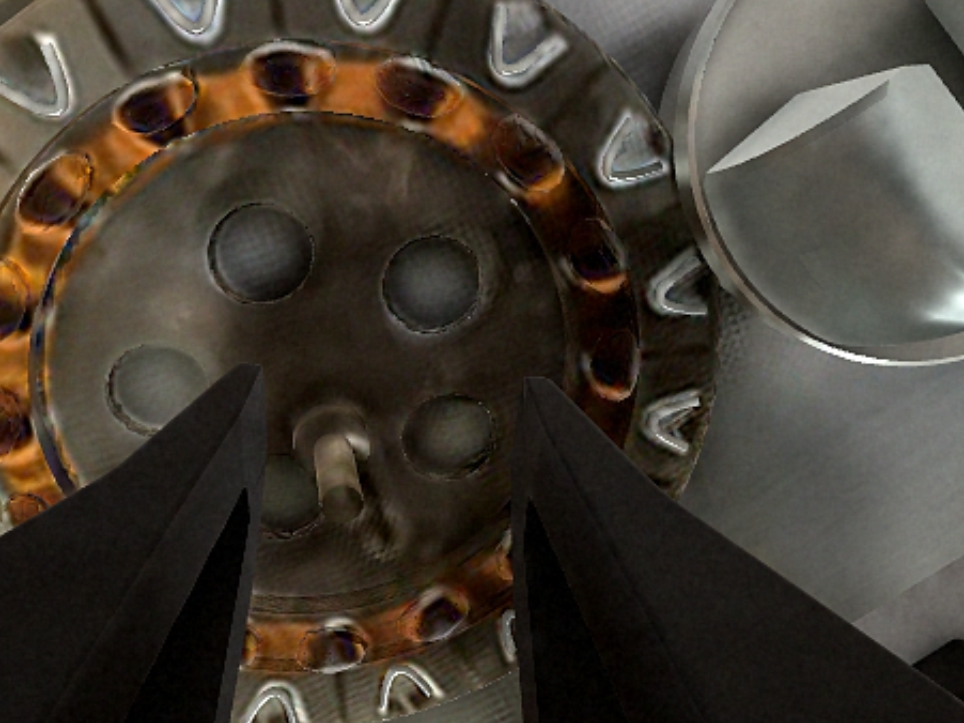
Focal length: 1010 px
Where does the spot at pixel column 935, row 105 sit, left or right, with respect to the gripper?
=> Right.
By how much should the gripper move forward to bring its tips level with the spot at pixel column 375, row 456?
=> Around 6.7 cm.
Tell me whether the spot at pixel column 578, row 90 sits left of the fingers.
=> No.
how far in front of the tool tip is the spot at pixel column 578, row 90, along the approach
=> Around 8.5 cm.
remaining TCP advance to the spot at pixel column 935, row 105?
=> Around 3.6 cm.
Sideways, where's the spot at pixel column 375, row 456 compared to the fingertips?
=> Left: 0.6 cm.
